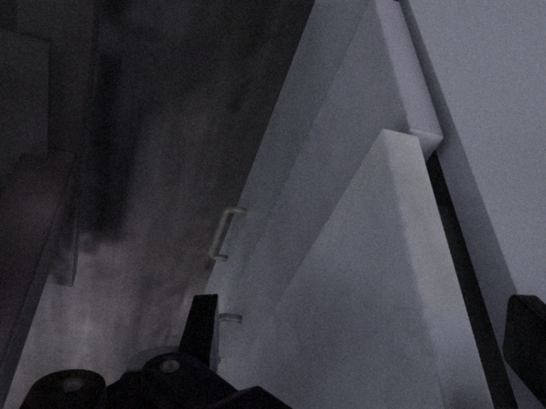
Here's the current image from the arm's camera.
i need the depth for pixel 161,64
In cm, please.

approx. 66.2 centimetres

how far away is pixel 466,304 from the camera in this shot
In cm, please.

approx. 21.1 centimetres

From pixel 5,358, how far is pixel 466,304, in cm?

approx. 42.4 centimetres

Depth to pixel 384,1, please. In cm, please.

approx. 32.5 centimetres

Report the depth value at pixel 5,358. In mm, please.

approx. 472 millimetres

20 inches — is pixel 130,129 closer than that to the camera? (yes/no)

no

